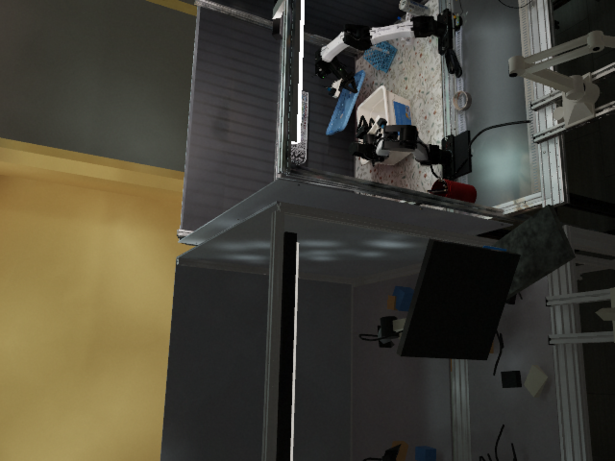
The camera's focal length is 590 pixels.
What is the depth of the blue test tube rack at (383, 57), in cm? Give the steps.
Actual span ≈ 14.4 cm
Edge pixels: (373, 66), (390, 43)
Apparent span = √((390 − 373)² + (66 − 43)²) = 29 px
Distance = focal length × actual span ÷ apparent span = 590 × 14.4 ÷ 29 = 293.0 cm
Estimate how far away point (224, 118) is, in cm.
290.8
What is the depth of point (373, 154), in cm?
242.7
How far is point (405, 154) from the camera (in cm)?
275.6
